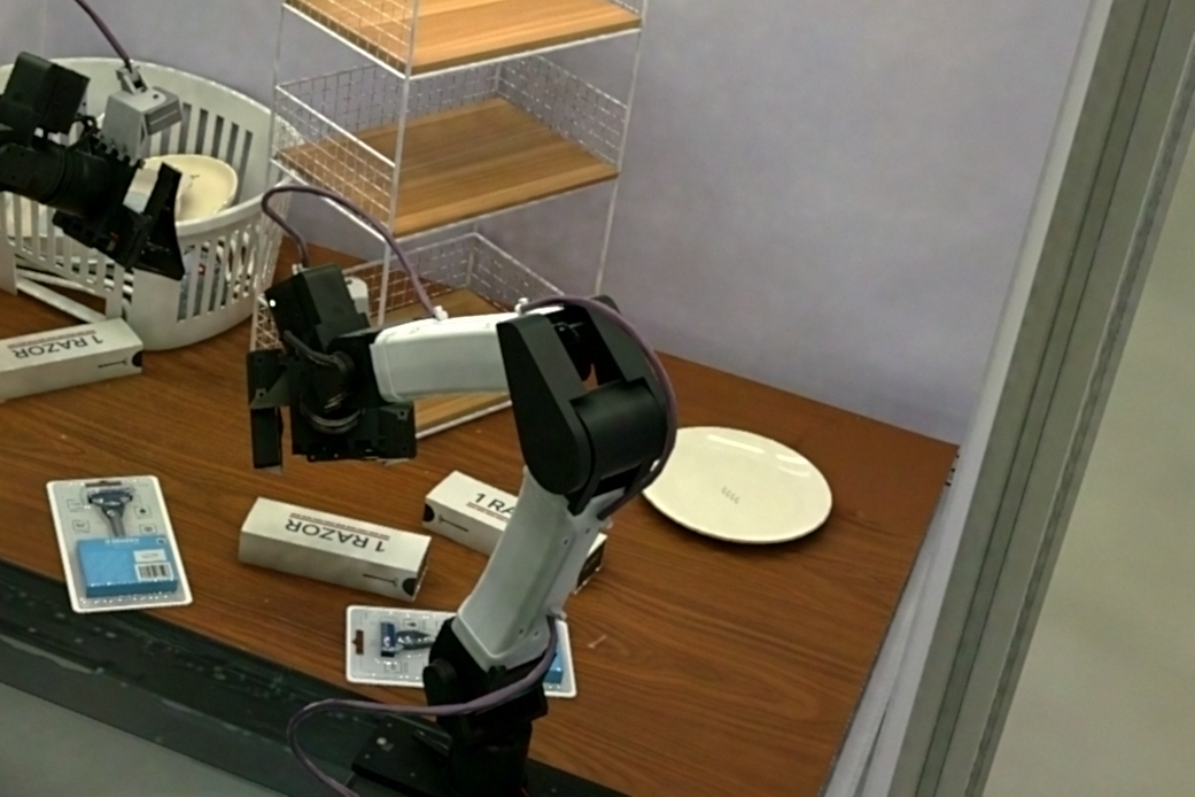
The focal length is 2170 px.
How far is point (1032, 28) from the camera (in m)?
2.101
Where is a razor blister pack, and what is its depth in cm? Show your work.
Pixel: (122, 540)
Endpoints: (60, 556), (173, 532)
Size in the image = √((173 − 60)² + (556 − 532)²) = 116 px
Physical size ≈ 10.7 cm
Distance = focal length × physical size ÷ size in the image = 2170 × 10.7 ÷ 116 = 200.2 cm
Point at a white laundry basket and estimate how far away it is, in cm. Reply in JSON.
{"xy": [152, 317], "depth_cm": 224.7}
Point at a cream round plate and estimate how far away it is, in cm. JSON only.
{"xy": [740, 471], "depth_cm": 219.9}
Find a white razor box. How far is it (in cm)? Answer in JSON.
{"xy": [14, 371], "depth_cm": 214.7}
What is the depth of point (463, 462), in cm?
215.9
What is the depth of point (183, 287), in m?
2.262
